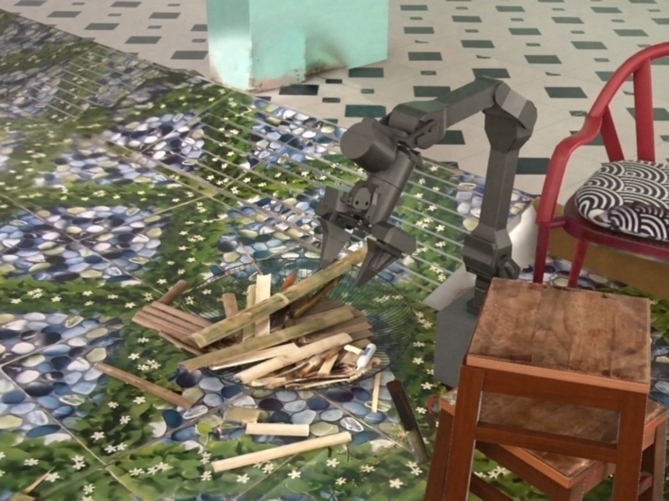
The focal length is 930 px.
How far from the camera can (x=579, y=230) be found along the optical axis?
1.71m

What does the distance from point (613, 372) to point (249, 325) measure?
0.90m

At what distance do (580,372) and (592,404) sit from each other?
1.85 inches

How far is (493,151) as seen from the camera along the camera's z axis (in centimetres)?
158.6

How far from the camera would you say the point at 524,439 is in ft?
3.94

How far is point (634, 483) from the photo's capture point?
1179 mm

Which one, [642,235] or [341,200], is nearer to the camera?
[341,200]

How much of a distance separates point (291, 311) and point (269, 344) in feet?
0.57

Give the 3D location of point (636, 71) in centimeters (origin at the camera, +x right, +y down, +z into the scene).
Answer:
(60.4, -36.0, 185.1)

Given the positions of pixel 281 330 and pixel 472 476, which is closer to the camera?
pixel 472 476

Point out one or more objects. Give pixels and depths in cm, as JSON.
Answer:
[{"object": "large pale bamboo slat", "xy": [256, 372], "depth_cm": 170.9}, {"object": "green bamboo strip", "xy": [254, 314], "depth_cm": 186.0}, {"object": "black wire basket", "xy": [327, 387], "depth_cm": 165.4}, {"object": "brown wooden stool", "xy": [526, 334], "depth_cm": 122.4}, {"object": "brown bamboo stick", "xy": [157, 390], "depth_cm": 173.7}, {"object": "long pale bamboo strip", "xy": [217, 464], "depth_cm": 155.1}]

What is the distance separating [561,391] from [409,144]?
416 mm

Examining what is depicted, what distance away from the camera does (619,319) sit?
1.26 metres

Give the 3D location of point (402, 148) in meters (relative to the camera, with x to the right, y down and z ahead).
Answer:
(0.101, -0.153, 1.387)

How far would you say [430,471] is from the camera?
1.37m

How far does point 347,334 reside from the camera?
1.84 meters

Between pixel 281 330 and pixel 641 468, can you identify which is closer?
pixel 641 468

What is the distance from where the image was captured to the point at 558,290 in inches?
52.38
